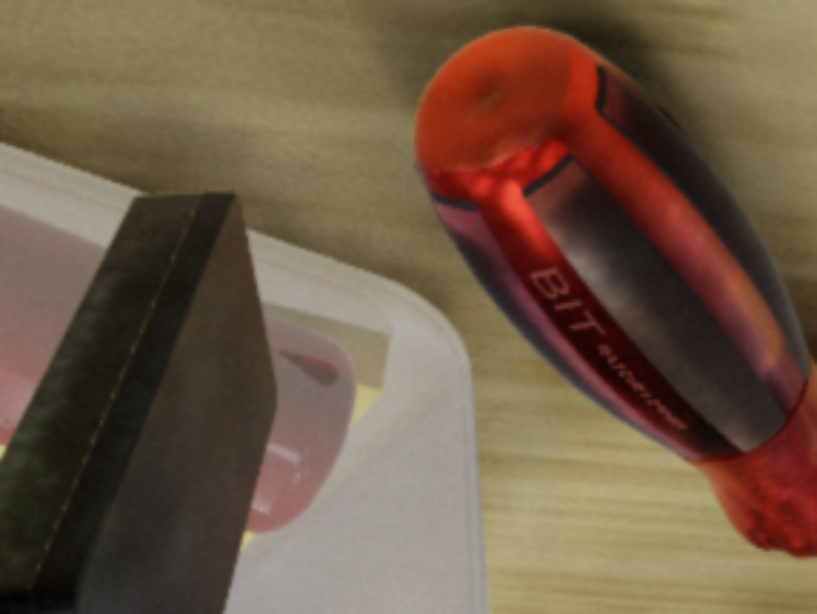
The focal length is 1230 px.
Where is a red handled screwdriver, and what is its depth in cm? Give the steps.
Pixel: (724, 384)
Edges: (586, 396), (767, 251)
Size in the image = √((767 − 586)² + (396 − 251)²) = 232 px
Real size ≈ 2.9 cm
Depth = focal length × real size ÷ size in the image = 1230 × 2.9 ÷ 232 = 15.4 cm
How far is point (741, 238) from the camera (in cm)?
14.7
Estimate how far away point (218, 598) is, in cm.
8.0
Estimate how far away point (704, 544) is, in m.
0.272
